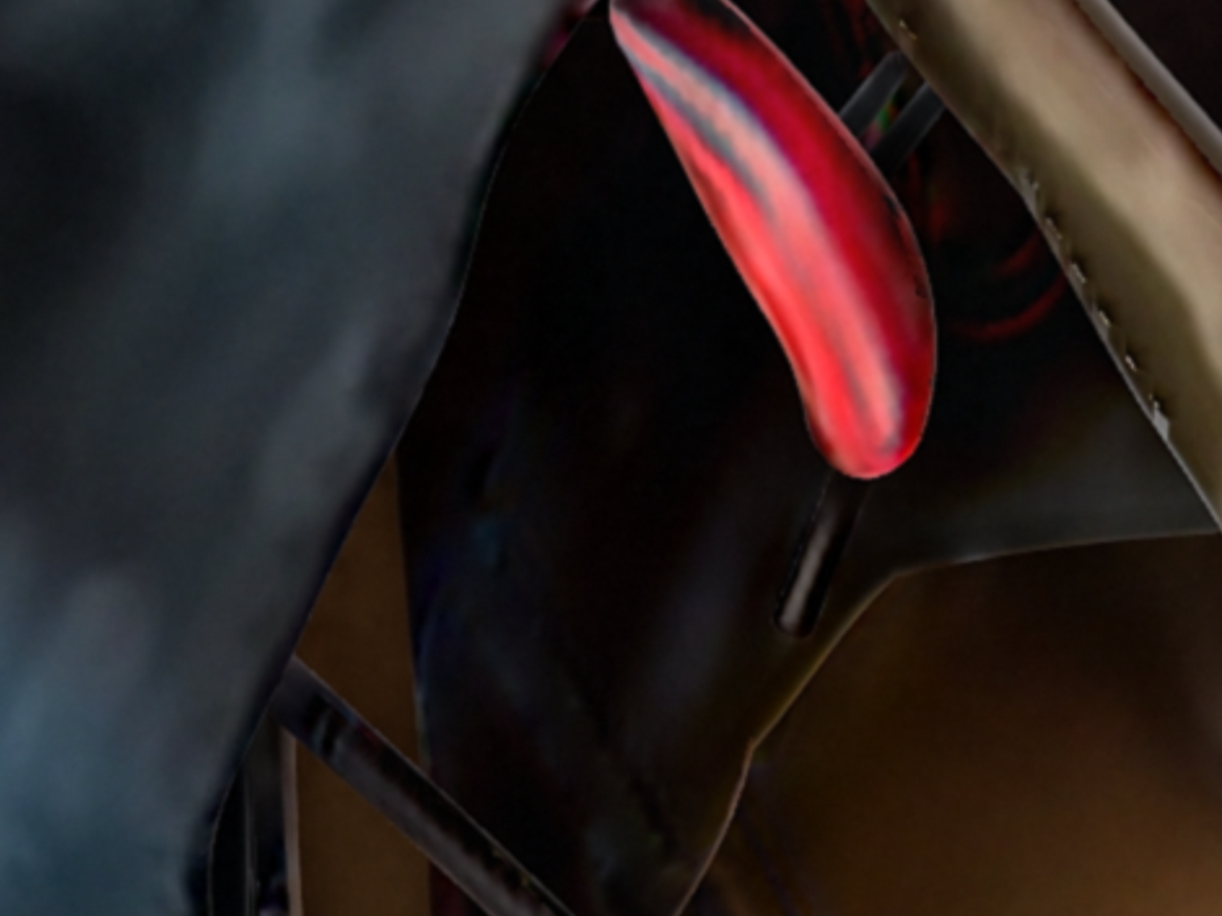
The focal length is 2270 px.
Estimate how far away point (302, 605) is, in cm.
25.5
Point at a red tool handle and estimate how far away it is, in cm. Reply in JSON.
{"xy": [764, 185], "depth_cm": 27.2}
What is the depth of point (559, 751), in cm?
30.3
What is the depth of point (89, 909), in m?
0.255
